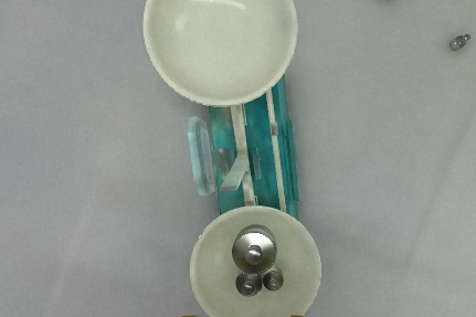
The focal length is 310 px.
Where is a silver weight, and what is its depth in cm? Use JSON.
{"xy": [254, 256], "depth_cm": 14.6}
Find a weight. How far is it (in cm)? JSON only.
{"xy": [272, 278], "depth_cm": 16.6}
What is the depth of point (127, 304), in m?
0.252
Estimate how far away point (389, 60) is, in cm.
24.2
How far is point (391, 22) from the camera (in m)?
0.240
